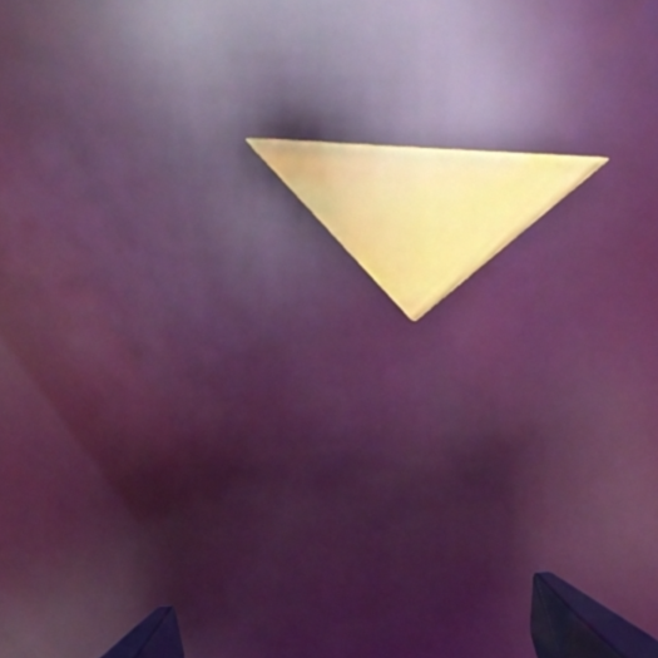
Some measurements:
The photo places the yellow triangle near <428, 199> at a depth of 114 mm.
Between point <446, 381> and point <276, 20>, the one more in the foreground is point <276, 20>.
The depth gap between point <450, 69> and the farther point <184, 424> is 23 mm.
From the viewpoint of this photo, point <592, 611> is 83 mm away.
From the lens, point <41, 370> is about 128 mm away.
